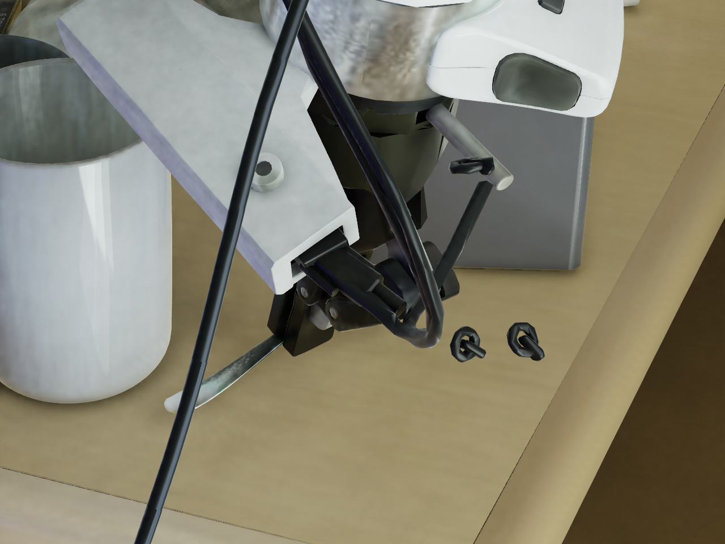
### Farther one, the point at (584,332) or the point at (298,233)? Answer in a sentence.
In terms of distance to the camera, between the point at (584,332) and the point at (298,233) the larger belongs to the point at (584,332).

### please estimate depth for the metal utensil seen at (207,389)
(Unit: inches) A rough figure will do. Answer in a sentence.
The metal utensil seen at (207,389) has a depth from the camera of 40 inches.

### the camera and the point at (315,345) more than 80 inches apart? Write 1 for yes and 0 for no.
0

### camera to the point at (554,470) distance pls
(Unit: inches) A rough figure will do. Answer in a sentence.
The point at (554,470) appears at a camera distance of 40 inches.

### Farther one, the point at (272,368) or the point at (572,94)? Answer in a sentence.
Of the point at (272,368) and the point at (572,94), the one farther from the camera is the point at (272,368).

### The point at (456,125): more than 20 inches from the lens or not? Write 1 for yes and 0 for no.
1

